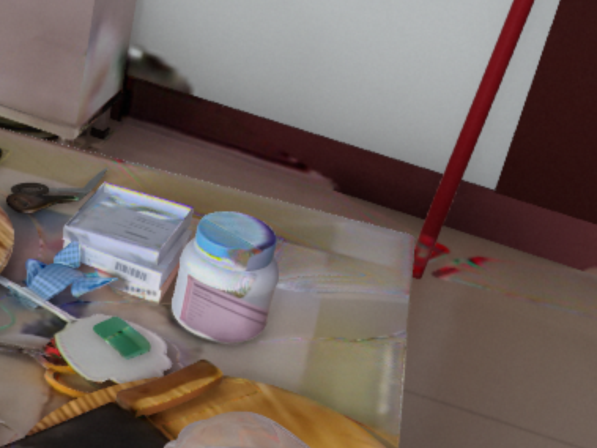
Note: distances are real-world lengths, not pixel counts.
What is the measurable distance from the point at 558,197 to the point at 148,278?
154.3 cm

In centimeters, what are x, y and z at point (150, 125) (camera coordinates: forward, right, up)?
(301.4, -35.8, 23.8)

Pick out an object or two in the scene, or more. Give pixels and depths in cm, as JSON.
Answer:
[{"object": "dark cleaver", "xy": [134, 444], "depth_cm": 123.0}, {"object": "black handled scissors", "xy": [38, 202], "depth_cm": 164.3}, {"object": "white box", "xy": [118, 267], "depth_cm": 149.6}]

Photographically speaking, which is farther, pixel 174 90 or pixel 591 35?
pixel 174 90

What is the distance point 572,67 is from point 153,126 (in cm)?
98.9

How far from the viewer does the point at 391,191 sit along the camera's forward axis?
2.93m

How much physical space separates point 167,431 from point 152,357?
141mm

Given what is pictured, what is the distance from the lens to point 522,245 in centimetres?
290.3

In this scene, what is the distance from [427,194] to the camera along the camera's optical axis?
2908 mm

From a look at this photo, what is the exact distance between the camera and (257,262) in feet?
4.71

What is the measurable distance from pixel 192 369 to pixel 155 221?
287 mm

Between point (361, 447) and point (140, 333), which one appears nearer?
point (361, 447)

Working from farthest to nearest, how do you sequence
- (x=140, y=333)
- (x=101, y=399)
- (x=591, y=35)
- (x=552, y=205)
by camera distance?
1. (x=552, y=205)
2. (x=591, y=35)
3. (x=140, y=333)
4. (x=101, y=399)

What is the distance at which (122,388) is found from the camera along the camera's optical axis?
1.32 meters

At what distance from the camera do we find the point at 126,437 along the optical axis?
4.055 feet

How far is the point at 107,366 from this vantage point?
136.2 cm

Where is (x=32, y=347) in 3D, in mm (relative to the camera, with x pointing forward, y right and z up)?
(1373, -295, -137)

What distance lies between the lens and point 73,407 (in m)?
1.27
